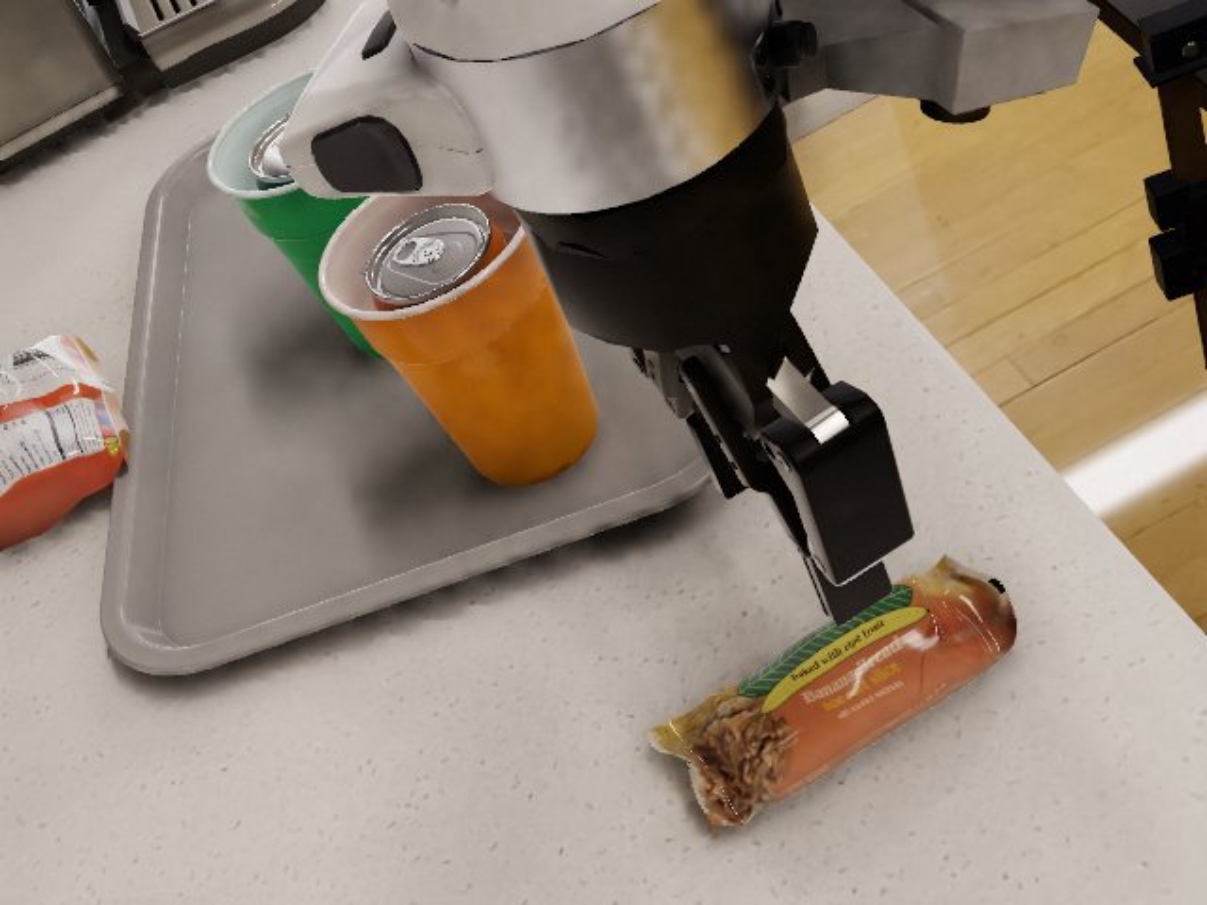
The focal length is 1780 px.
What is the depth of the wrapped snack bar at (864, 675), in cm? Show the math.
Actual span ≈ 12.6 cm
Endpoints: (690, 780), (1006, 590)
Apparent span = √((1006 − 690)² + (780 − 590)²) = 369 px
Depth = focal length × actual span / apparent span = 1780 × 12.6 / 369 = 60.8 cm
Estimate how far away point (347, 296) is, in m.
0.714
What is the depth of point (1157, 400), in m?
1.807
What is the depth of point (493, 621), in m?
0.712
